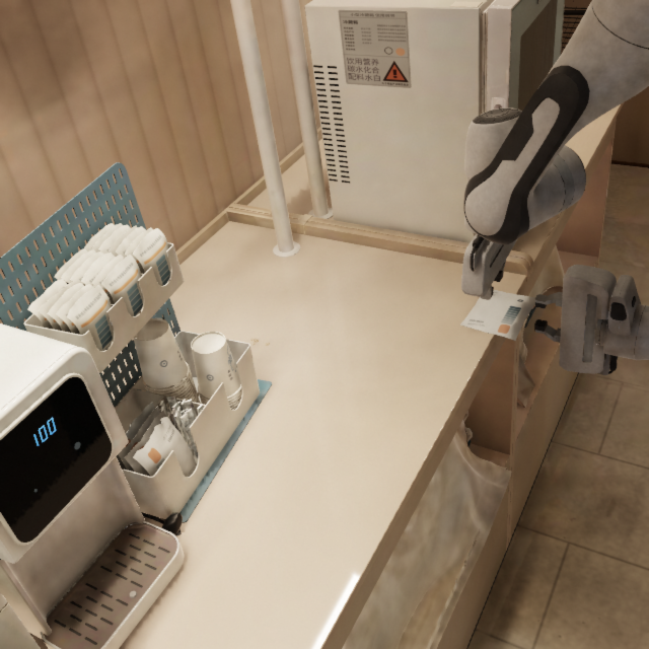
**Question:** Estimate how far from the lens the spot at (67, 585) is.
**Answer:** 93.1 cm

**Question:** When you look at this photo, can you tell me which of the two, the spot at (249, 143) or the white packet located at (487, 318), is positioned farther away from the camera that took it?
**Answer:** the spot at (249, 143)

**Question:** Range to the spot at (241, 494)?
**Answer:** 105.3 cm

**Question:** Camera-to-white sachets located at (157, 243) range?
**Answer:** 98.1 cm

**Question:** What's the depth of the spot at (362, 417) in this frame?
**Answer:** 114.1 cm

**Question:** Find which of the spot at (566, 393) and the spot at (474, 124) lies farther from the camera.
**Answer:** the spot at (566, 393)

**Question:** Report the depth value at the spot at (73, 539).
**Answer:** 92.4 cm

